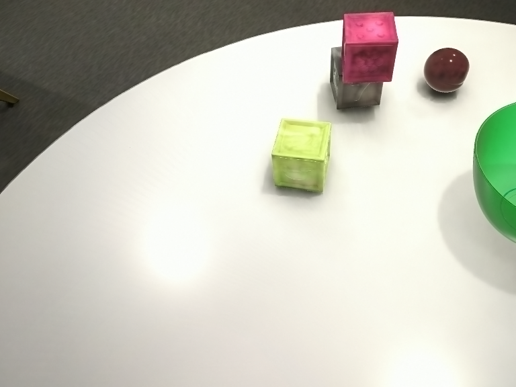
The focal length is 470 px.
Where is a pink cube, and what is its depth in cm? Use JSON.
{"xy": [378, 51], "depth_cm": 49.9}
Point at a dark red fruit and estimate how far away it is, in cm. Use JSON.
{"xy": [443, 73], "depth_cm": 55.2}
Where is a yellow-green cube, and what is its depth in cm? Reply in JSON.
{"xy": [297, 138], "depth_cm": 49.2}
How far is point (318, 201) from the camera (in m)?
0.51
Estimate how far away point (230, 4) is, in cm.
208.7
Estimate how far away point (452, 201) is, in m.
0.49
